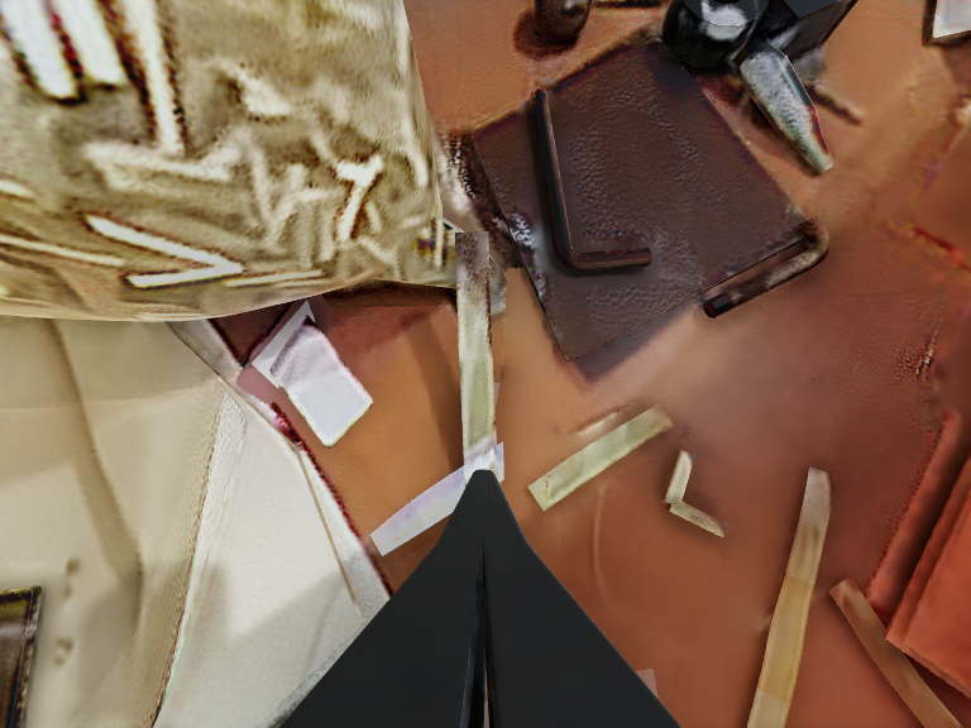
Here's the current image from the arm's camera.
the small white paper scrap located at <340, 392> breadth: 2.0 cm
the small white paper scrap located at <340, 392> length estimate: 4.0 cm
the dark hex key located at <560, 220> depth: 14.3 cm
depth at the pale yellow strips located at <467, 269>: 11.3 cm
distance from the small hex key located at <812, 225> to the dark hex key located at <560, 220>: 8.0 cm
